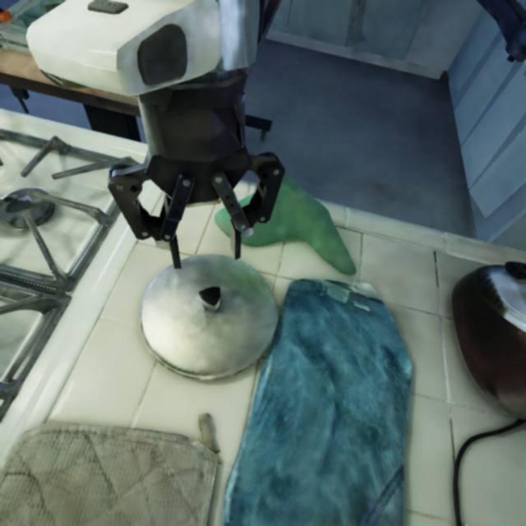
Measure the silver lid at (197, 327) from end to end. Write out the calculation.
Actual span: about 15.5 cm
Endpoints: (161, 364), (255, 270)
Apparent span = sqrt((255 - 161)^2 + (364 - 270)^2) = 133 px
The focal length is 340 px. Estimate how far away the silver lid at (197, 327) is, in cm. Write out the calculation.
Distance from the camera = focal length * actual span / apparent span = 340 * 15.5 / 133 = 39.6 cm
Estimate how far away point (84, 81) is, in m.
0.158
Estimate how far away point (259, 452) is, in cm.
33.3
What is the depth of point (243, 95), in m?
0.235
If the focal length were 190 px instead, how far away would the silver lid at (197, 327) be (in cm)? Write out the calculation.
Distance from the camera = focal length * actual span / apparent span = 190 * 15.5 / 133 = 22.1 cm
